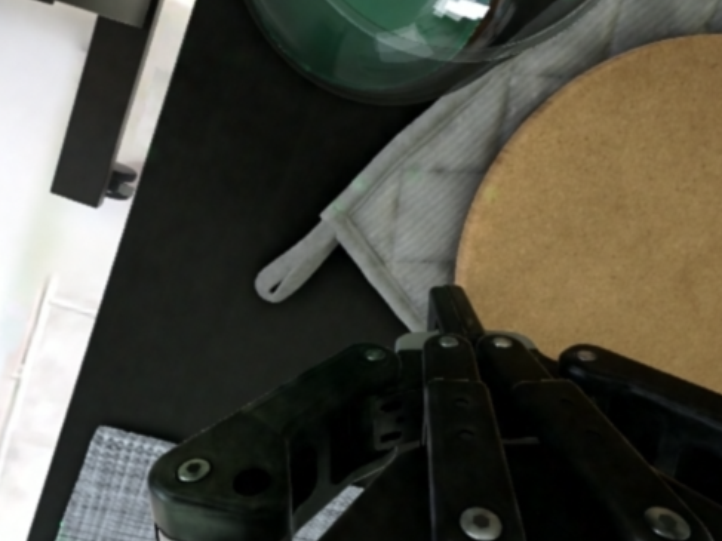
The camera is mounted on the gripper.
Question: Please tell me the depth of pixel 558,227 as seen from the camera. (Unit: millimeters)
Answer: 201 mm.

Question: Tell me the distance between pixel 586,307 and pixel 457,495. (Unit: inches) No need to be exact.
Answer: 6 in.

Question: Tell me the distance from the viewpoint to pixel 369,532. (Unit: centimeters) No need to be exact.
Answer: 8 cm.

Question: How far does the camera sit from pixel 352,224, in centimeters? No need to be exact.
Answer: 20 cm.

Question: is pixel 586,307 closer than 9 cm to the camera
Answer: No.

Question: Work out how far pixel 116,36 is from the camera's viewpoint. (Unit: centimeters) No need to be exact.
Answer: 73 cm.

